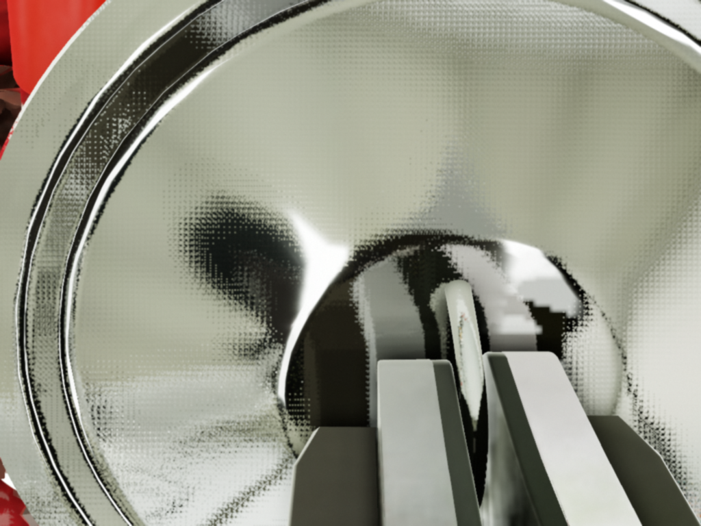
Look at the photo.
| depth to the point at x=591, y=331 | 3.0 in |
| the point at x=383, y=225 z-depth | 2.8 in |
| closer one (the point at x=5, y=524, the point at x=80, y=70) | the point at x=80, y=70 |
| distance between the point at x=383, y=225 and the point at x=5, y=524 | 5.8 in |
